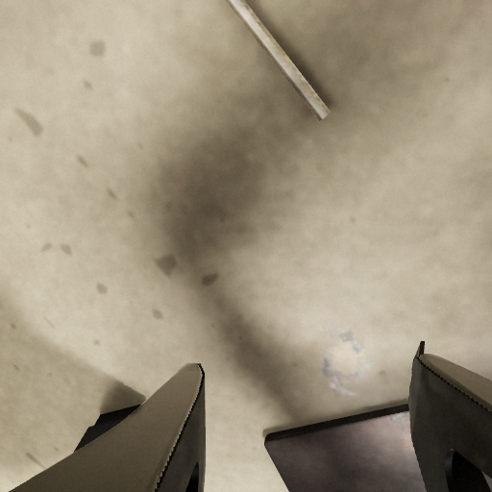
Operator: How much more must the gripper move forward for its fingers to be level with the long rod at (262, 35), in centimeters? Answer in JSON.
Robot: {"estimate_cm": 20.3}
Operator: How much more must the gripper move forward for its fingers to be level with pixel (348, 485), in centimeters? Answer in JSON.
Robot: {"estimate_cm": 20.5}
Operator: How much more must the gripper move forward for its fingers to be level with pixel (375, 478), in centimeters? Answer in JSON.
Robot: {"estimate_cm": 20.1}
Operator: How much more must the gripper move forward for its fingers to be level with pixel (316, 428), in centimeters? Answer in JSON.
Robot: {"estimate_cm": 20.9}
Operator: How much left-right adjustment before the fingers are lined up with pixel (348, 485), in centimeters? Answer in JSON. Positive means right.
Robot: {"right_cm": 6.1}
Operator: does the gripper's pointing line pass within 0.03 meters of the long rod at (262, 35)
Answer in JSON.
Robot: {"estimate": false}
